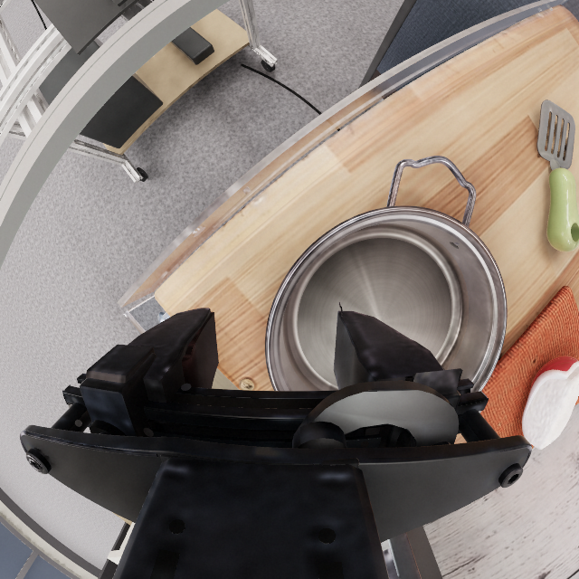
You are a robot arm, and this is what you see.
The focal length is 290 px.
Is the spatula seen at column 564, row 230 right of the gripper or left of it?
right
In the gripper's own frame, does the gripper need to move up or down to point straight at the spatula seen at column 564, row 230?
up
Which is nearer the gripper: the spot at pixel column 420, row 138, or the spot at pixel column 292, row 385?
spot at pixel column 292, row 385
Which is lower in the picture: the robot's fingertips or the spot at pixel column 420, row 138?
the robot's fingertips
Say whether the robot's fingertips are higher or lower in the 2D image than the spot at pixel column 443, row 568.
higher
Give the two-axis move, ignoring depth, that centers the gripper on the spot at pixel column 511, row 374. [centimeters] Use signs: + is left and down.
-12.8, 3.7
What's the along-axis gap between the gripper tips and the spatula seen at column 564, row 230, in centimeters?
1.3
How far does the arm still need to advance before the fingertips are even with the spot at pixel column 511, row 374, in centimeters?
1.6
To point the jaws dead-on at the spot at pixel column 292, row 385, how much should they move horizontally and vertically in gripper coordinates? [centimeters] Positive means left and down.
-0.6, 2.5
